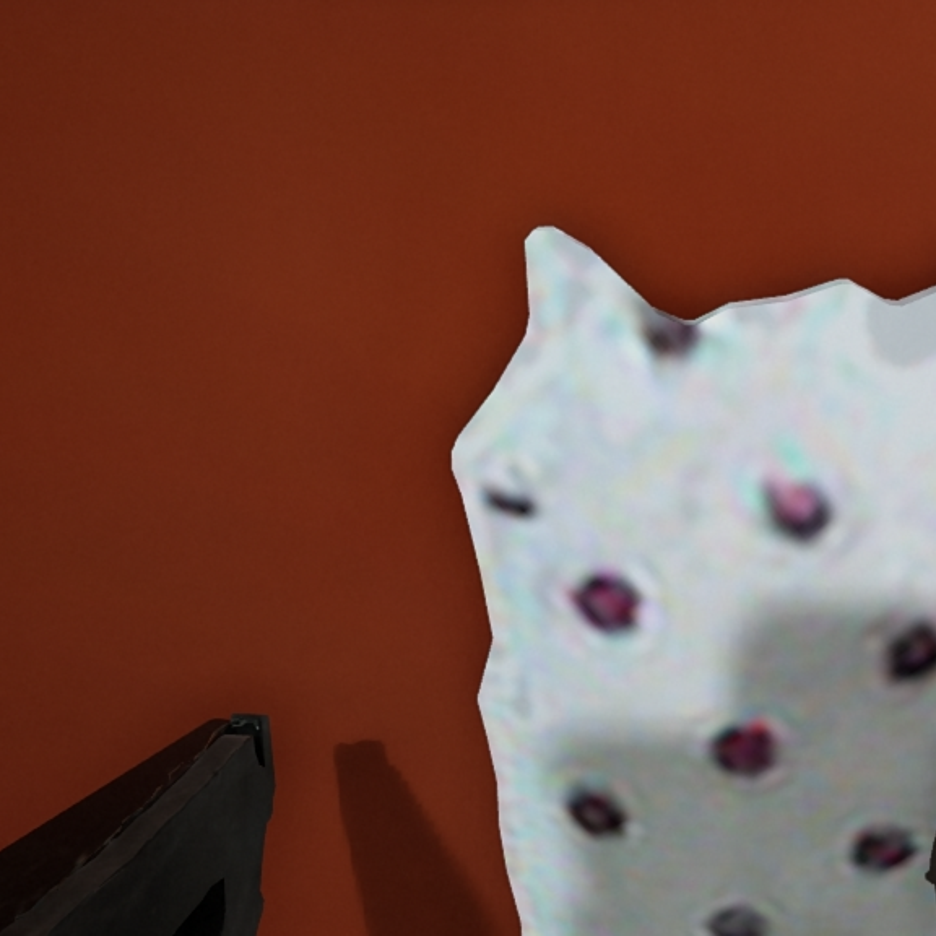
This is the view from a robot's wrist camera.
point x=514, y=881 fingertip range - 3.8 cm
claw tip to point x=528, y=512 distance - 2.7 cm
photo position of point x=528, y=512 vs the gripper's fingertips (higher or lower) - higher
